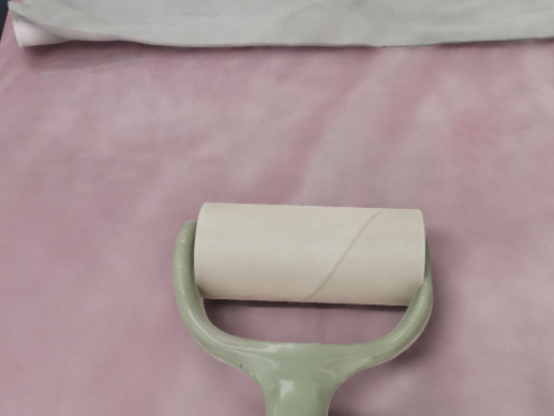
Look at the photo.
the spot at pixel (472, 8) compared to the spot at pixel (300, 394), nearer: spot at pixel (300, 394)
farther from camera (the spot at pixel (382, 28) vs the paper roll at (378, 262)): spot at pixel (382, 28)
the spot at pixel (102, 23) depth estimate (cm): 39.2
point-to-point distance the spot at pixel (418, 252)–the paper roll at (378, 262) (cm): 1.7
the spot at pixel (207, 341) camera distance (cm): 25.1
the spot at pixel (418, 252) vs the spot at pixel (190, 8) nearer: spot at pixel (418, 252)
range the spot at pixel (382, 28) to the spot at pixel (102, 23) (cm): 17.2
